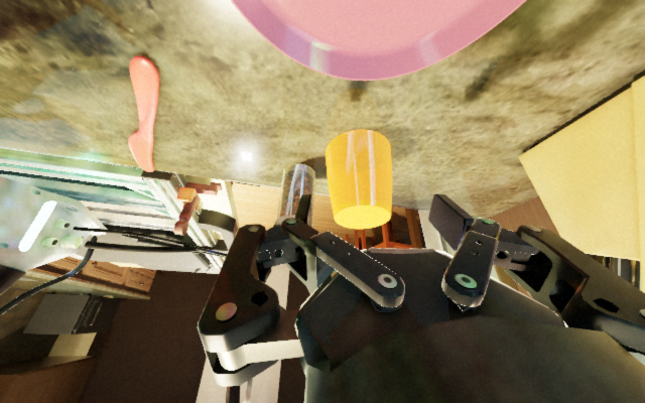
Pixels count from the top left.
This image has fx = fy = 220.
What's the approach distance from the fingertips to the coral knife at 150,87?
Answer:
Approx. 4.7 centimetres.
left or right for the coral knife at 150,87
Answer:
I'm going with left.
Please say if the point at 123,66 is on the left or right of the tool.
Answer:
Left, judging by the image.
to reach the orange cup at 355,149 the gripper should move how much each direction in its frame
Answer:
It's 0.4 centimetres left, 2.8 centimetres up and 5.9 centimetres forward.
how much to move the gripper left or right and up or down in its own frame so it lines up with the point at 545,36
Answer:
To center the point at 545,36 on the tool axis, the gripper moves 11.6 centimetres right and 11.1 centimetres up.
